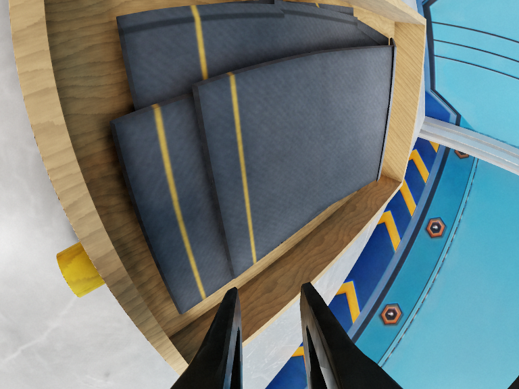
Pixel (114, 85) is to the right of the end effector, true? no
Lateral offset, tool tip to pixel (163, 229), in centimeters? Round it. left 4
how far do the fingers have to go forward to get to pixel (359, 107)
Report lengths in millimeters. 104
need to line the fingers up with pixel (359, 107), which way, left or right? right
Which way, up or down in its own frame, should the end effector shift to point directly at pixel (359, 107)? up
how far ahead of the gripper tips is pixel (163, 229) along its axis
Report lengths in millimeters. 20
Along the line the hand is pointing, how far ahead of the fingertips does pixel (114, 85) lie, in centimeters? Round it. 3
